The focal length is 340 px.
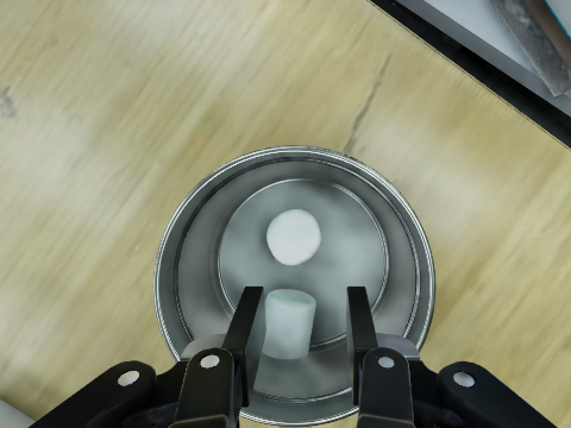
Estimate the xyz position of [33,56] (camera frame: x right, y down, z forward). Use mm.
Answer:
(-161, -102, 239)

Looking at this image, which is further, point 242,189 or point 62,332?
point 62,332

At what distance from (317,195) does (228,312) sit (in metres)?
0.09

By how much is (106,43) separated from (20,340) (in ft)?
0.66

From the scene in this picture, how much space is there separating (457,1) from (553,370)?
27.7cm

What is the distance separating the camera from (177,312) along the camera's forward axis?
6.20 inches

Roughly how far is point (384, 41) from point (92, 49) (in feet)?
0.62

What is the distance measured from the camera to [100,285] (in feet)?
0.78

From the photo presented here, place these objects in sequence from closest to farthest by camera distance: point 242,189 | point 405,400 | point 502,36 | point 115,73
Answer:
point 405,400, point 242,189, point 115,73, point 502,36

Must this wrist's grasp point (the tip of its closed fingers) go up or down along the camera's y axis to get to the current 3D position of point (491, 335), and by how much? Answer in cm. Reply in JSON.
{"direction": "down", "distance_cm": 4.2}

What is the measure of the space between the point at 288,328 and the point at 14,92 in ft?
0.76

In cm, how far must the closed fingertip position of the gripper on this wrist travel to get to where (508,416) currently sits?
7.8

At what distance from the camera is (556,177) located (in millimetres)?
207

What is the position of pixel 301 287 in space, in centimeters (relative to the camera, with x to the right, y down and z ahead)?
(1.0, 4.4, 20.5)

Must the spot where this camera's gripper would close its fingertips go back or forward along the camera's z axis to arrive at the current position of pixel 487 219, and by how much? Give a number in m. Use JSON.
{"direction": "forward", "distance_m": 0.075}

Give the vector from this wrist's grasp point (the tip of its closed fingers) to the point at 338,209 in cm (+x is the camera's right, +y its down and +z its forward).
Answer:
(2.3, -4.0, 6.4)

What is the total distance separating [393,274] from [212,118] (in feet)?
0.49

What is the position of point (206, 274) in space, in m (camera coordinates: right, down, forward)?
(-0.043, 0.033, 0.196)

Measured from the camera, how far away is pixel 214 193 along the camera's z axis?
0.16 meters

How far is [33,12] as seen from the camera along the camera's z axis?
9.40 inches

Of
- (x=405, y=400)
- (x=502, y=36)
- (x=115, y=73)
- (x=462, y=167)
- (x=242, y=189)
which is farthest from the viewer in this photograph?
(x=502, y=36)

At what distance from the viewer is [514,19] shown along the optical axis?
0.24m

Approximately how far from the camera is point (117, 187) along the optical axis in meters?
0.24

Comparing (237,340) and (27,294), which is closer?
(237,340)

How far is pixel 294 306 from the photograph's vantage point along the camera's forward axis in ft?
0.59

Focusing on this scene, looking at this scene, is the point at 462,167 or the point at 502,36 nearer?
the point at 462,167

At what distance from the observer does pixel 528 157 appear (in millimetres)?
209
